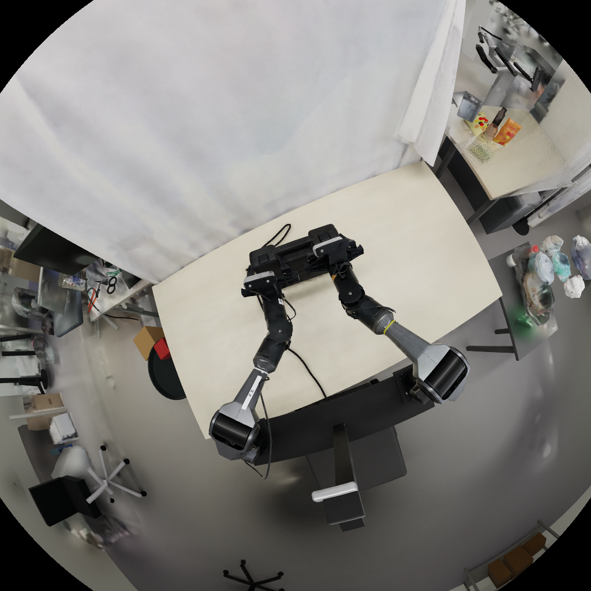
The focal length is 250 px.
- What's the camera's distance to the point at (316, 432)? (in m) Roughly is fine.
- 0.78 meters.
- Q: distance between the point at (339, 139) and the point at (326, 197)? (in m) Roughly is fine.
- 0.31 meters.
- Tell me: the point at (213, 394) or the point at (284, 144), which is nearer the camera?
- The point at (284, 144).
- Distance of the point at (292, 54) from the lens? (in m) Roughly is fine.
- 0.33 meters.
